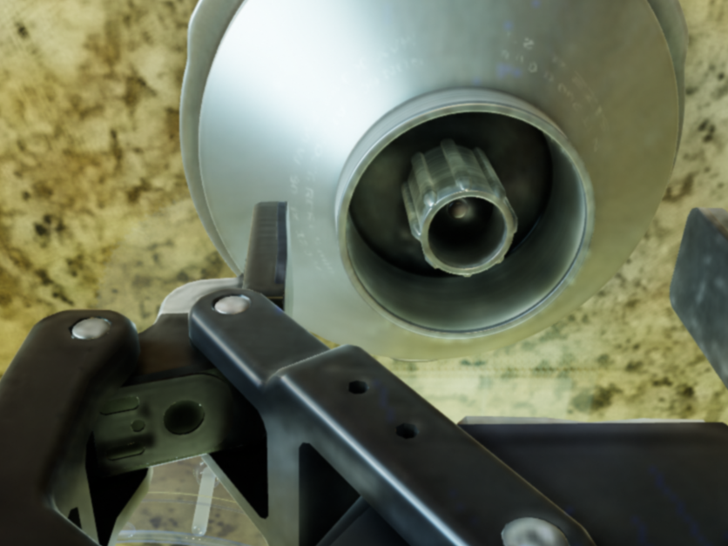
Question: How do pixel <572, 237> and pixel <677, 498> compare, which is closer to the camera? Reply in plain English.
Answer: Should be pixel <677, 498>.

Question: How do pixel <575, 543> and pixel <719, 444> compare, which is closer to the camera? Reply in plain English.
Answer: Should be pixel <575, 543>.

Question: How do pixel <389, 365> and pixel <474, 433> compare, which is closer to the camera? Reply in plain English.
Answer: Should be pixel <474, 433>.

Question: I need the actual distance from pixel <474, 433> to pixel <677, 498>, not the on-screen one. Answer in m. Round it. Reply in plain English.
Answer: It's about 0.02 m.

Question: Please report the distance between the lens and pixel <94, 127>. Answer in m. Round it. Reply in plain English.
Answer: 0.25 m.

